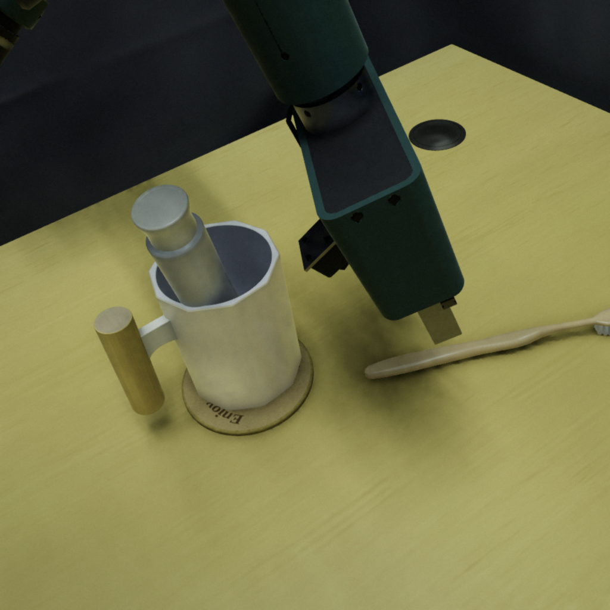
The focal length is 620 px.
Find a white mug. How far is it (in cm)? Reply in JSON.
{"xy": [224, 351], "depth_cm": 39.5}
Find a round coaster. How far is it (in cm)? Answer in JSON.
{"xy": [257, 419], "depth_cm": 43.6}
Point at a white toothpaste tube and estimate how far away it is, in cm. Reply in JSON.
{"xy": [190, 272], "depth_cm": 34.4}
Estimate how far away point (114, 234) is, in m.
0.612
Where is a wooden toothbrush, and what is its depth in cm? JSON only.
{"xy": [603, 328], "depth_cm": 44.9}
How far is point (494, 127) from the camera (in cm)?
65.3
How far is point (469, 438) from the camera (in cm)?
40.9
